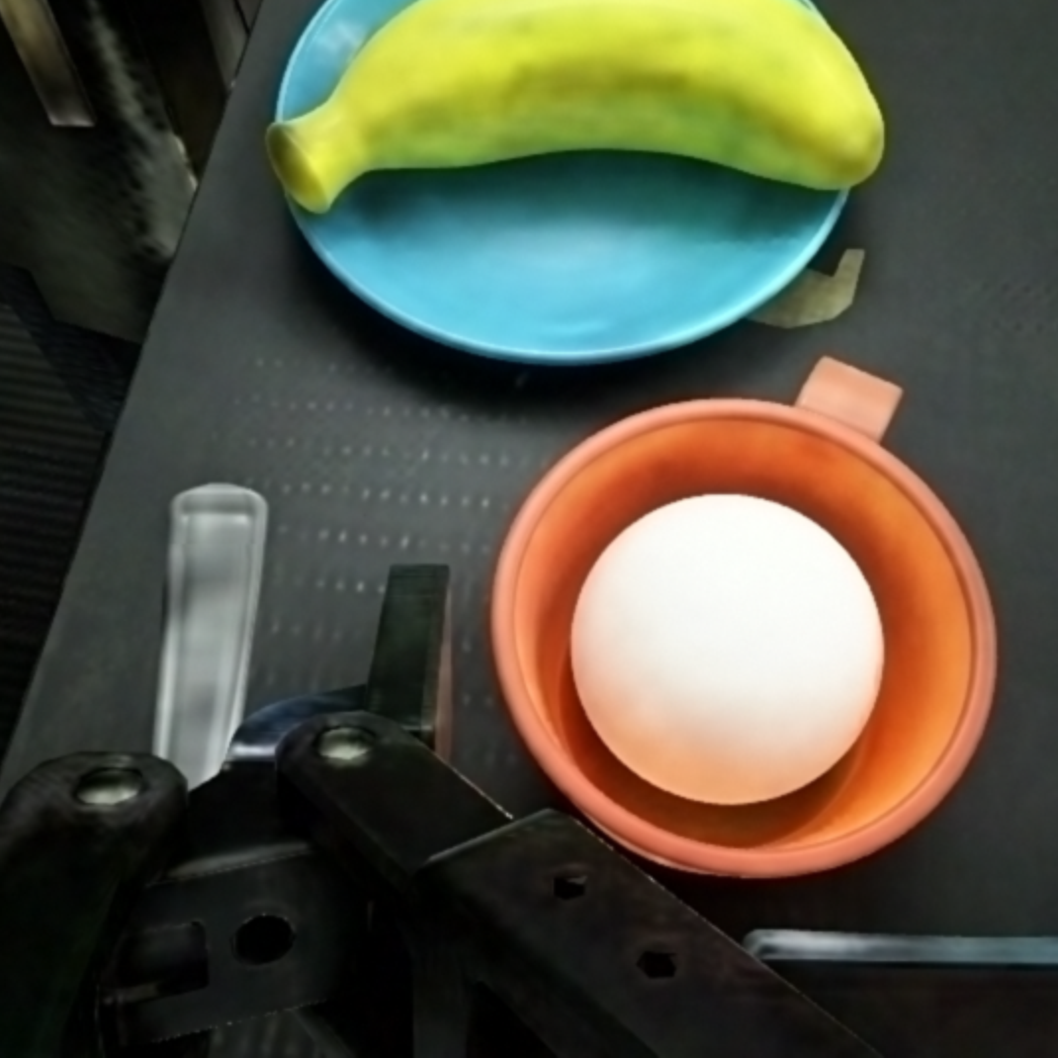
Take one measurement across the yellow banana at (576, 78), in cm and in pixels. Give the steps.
Actual size ~ 8.1 cm
Edge pixels: (334, 90), (858, 66)
Size in pixels = sqrt((858 - 334)**2 + (90 - 66)**2) = 525 px
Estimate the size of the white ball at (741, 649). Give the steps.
Actual size ~ 3.8 cm
Edge pixels: (571, 649), (883, 649)
Size in pixels = 883 - 571 = 312 px
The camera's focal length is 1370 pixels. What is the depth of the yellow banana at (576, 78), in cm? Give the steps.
Distance = focal length * actual size / size in pixels = 1370 * 8.1 / 525 = 21.1 cm
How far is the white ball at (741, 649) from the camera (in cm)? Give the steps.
Distance = focal length * actual size / size in pixels = 1370 * 3.8 / 312 = 16.7 cm
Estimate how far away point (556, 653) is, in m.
0.189
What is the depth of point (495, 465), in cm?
21.7
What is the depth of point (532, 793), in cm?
19.5
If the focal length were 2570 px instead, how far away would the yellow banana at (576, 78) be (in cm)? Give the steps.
Distance = focal length * actual size / size in pixels = 2570 * 8.1 / 525 = 39.7 cm
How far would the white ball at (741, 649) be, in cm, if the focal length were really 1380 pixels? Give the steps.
Distance = focal length * actual size / size in pixels = 1380 * 3.8 / 312 = 16.8 cm
